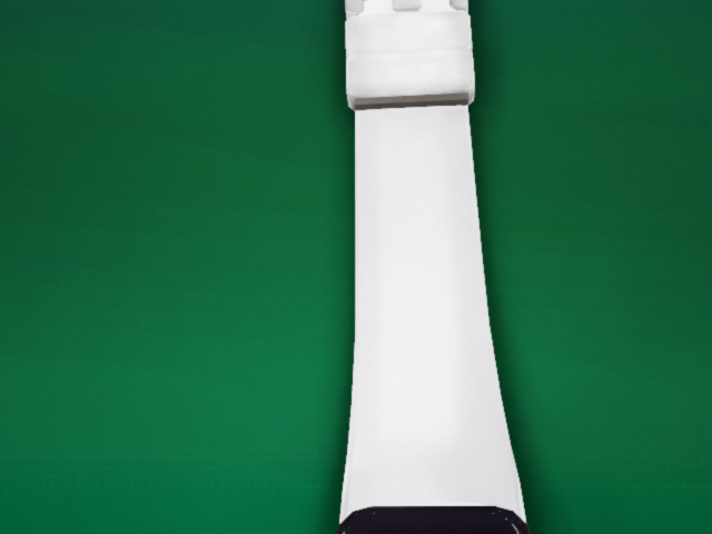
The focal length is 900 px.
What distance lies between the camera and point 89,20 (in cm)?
15.7

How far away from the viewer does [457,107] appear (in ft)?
0.46

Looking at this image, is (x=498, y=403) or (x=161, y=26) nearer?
(x=498, y=403)

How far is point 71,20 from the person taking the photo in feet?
0.52

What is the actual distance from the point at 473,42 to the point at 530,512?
7.7 centimetres

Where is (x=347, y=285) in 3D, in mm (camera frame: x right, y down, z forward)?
(-1, 3, 134)

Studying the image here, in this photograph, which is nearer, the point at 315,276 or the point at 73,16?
the point at 315,276

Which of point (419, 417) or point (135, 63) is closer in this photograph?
point (419, 417)

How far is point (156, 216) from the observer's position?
0.14 meters

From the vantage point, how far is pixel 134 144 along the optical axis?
146 millimetres

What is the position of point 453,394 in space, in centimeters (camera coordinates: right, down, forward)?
(1.3, 1.7, 12.0)

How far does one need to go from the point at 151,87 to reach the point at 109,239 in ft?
0.09

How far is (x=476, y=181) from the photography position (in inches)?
5.48

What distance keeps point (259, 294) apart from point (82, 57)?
55 millimetres

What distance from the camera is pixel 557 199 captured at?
137mm

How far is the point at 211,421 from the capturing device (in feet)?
0.41
